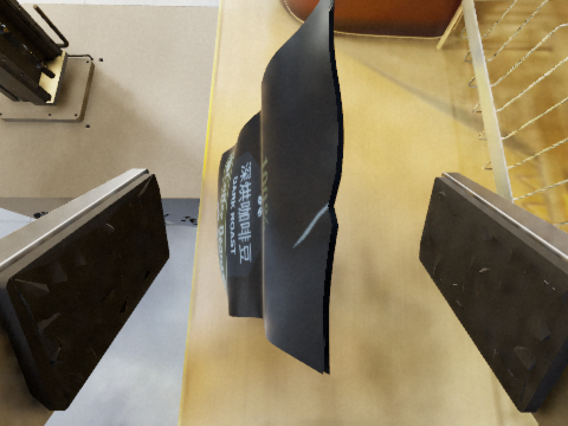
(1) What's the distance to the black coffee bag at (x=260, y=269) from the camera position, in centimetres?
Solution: roughly 16.2 centimetres
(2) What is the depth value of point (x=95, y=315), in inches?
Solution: roughly 2.1 inches
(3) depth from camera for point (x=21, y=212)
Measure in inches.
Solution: roughly 32.9 inches
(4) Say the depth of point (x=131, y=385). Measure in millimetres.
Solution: roughly 909 millimetres
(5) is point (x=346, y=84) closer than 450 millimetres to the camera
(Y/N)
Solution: Y
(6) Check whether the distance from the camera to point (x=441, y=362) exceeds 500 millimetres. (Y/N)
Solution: N
